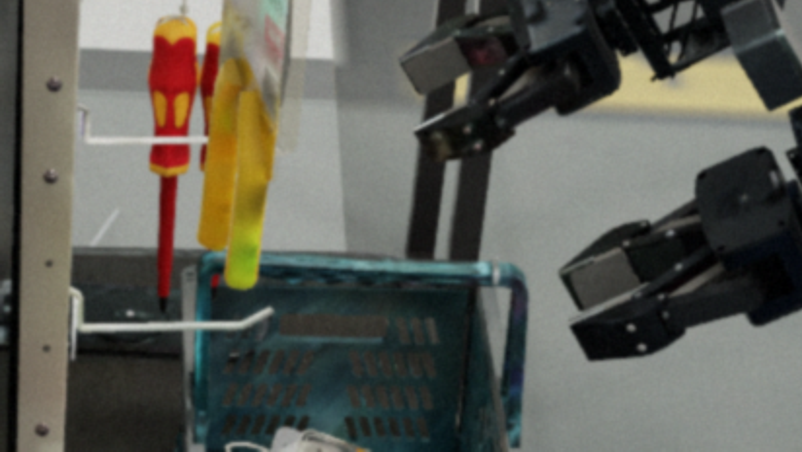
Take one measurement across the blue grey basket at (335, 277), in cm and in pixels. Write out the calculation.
Actual size ≈ 22.2 cm
Opposite edges: (179, 350), (525, 360)
Size in the image = √((525 − 179)² + (360 − 350)²) = 346 px
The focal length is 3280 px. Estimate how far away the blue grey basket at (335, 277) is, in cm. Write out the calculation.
Distance from the camera = focal length × actual size / size in the image = 3280 × 22.2 / 346 = 210.5 cm
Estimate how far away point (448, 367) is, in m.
2.160
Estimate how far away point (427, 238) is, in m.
3.651
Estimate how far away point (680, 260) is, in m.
1.782
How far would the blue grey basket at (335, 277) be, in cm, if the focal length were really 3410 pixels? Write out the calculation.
Distance from the camera = focal length × actual size / size in the image = 3410 × 22.2 / 346 = 218.8 cm
